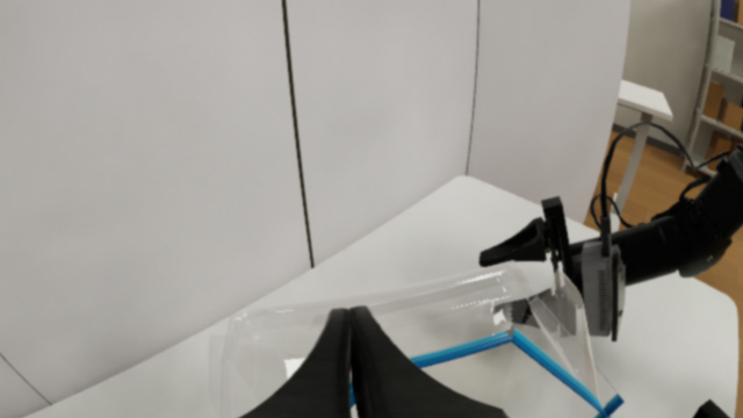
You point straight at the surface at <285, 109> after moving 5.4 centimetres left and 7.3 centimetres up.
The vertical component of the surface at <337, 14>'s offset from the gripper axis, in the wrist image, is 17.9 centimetres up.
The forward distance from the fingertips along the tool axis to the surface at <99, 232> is 15.8 centimetres.
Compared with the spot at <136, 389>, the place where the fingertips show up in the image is higher.
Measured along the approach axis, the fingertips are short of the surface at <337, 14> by 28.6 centimetres.
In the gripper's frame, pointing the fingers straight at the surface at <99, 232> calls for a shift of 21.8 centimetres left and 2.9 centimetres down.
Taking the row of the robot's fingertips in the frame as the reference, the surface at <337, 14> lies above it.
